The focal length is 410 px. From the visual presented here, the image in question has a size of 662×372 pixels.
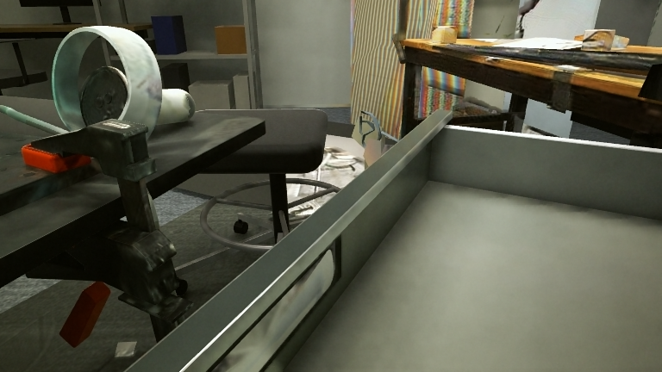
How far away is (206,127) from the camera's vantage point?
1.323 ft

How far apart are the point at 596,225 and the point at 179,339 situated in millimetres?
350

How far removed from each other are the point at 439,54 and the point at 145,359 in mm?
1306

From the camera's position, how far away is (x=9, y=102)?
51.4 cm

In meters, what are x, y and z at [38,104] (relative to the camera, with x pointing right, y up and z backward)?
(-0.355, 0.099, -0.500)

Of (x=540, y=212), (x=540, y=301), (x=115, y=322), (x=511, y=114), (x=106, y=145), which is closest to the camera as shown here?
(x=106, y=145)

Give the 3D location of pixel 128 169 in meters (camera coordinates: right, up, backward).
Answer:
(-0.114, 0.009, -0.233)

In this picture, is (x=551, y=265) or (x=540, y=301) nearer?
(x=540, y=301)

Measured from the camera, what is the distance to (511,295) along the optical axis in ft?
0.874

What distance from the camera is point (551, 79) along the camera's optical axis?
821mm

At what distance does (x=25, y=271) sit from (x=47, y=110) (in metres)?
0.341

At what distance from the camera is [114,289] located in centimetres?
134.9

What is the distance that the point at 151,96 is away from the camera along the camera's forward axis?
305 mm

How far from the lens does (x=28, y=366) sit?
1063mm

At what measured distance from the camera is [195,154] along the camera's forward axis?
328 mm

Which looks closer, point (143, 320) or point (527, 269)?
point (527, 269)

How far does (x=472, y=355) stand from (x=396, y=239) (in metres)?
0.122

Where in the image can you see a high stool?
[289,152]
